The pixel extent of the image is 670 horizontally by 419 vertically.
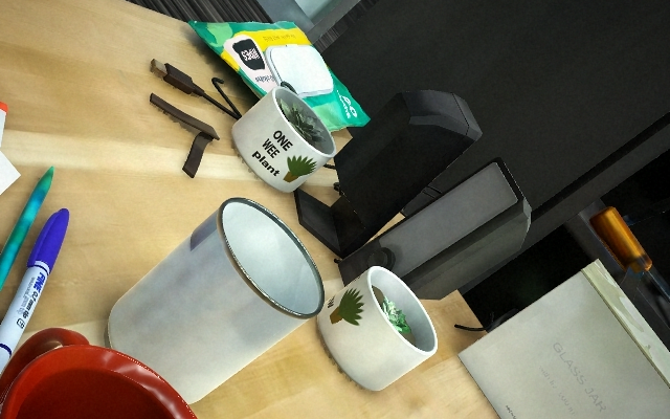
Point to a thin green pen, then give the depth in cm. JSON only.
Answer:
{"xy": [20, 236], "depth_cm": 40.0}

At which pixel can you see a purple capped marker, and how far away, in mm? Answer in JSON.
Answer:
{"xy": [15, 329], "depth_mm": 355}

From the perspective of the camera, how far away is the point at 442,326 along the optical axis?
80.5 centimetres

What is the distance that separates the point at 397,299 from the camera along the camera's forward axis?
639 millimetres

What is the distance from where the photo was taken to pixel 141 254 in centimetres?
48.4

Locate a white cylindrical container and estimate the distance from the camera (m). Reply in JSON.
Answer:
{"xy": [172, 311], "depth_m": 0.380}

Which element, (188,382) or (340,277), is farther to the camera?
(340,277)

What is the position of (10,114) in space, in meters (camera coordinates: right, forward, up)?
(-0.194, 0.471, 0.057)

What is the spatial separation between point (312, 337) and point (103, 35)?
293 mm

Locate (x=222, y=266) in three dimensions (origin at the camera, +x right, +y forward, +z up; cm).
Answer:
(-5.3, 36.7, -2.7)

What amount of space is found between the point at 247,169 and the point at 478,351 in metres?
0.294

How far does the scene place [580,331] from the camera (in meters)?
0.732

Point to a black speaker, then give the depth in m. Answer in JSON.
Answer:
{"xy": [441, 240], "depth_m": 0.642}

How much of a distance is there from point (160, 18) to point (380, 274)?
330mm

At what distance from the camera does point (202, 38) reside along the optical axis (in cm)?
75.5

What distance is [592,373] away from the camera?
0.728 metres

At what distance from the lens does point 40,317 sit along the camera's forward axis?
0.386m

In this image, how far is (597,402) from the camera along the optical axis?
727mm

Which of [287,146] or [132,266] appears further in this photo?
[287,146]

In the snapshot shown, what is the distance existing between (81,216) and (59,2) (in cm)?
22.8

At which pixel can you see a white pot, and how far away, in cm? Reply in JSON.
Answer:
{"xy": [375, 335], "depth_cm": 56.7}

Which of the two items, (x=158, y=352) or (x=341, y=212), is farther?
(x=341, y=212)
